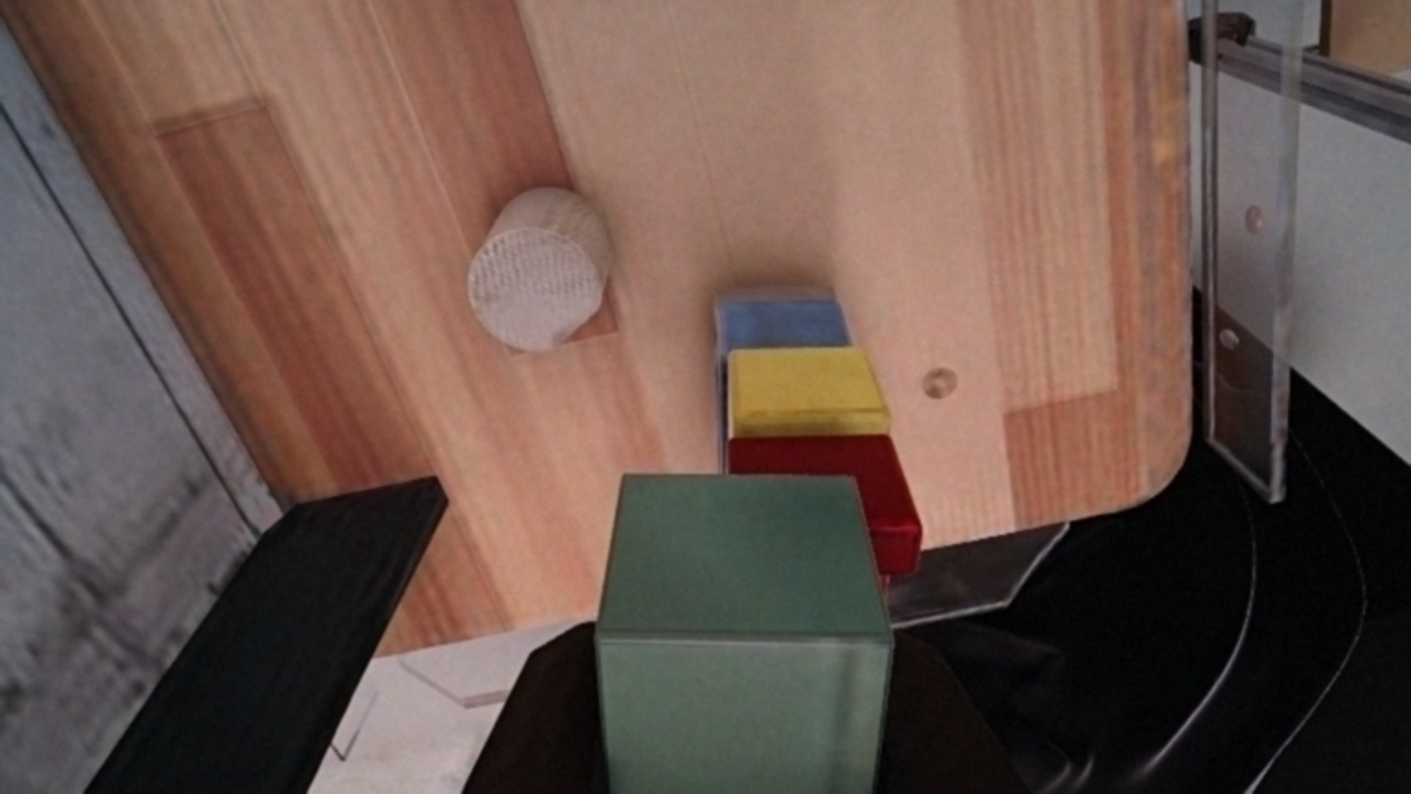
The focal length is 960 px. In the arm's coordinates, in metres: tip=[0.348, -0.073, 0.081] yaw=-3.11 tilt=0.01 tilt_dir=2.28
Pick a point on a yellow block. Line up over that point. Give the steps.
Yellow block: at (754, 383)
Where the gripper would land: (721, 380)
Error right in the picture: about 0.005 m
Error up in the picture: about 0.009 m
Picture right, in the arm's axes = (cos(yaw), sin(yaw)) = (cos(-3.11), sin(-3.11)) = (-1.000, -0.032)
Picture up, in the arm's axes = (-sin(yaw), cos(yaw)) = (0.032, -1.000)
Move = error right * picture right + error up * picture up = 0.005 * (-1.000, -0.032) + 0.009 * (0.032, -1.000) = (-0.005, -0.009) m
Target = tip + move = (0.348, -0.073) + (-0.005, -0.009) = (0.343, -0.082) m
Distance to move = sqrt((-0.005)^2 + (-0.009)^2) = 0.010 m
Lined up already (within 0.02 m)? 0.010 < 0.02, so yes
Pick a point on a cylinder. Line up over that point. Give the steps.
Cylinder: at (548, 272)
Where the gripper would land: (721, 380)
Error right in the picture: about -0.036 m
Error up in the picture: about 0.018 m
Picture right, in the arm's axes = (cos(yaw), sin(yaw)) = (cos(-3.11), sin(-3.11)) = (-1.000, -0.032)
Picture up, in the arm's axes = (-sin(yaw), cos(yaw)) = (0.032, -1.000)
Move = error right * picture right + error up * picture up = -0.036 * (-1.000, -0.032) + 0.018 * (0.032, -1.000) = (0.037, -0.017) m
Target = tip + move = (0.348, -0.073) + (0.037, -0.017) = (0.385, -0.090) m
Distance to move = sqrt(0.037^2 + (-0.017)^2) = 0.041 m
Lined up already (within 0.02 m)? 0.041 >= 0.02, so no
